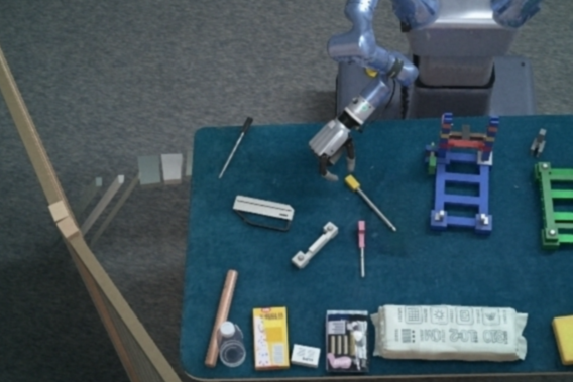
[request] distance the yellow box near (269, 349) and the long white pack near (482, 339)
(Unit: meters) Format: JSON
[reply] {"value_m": 0.50}
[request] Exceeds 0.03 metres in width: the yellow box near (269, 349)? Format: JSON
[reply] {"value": true}
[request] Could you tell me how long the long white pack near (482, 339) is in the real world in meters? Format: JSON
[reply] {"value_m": 0.34}
